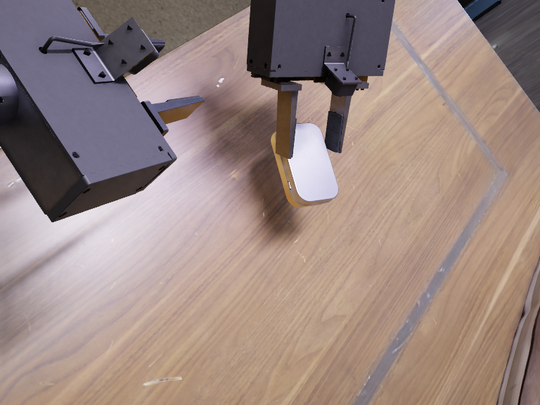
[request] Depth of point x=22, y=70 from the viewer?
[reply] It's 311 mm away.
[request] How far into the scene is point x=252, y=95, counting from the camera?
[reply] That's 712 mm.
[request] How far into the scene is point x=392, y=266, counting from the camera?
[reply] Roughly 743 mm.
[request] Estimate the camera's range to point x=443, y=76.
[reply] Roughly 940 mm.
[request] What depth would a depth sensor at the camera report for point x=15, y=51?
[reply] The depth is 315 mm.
[request] How far away does point x=489, y=293 sit from the point where this was shot?
[reply] Point x=489, y=293 sits about 826 mm away.
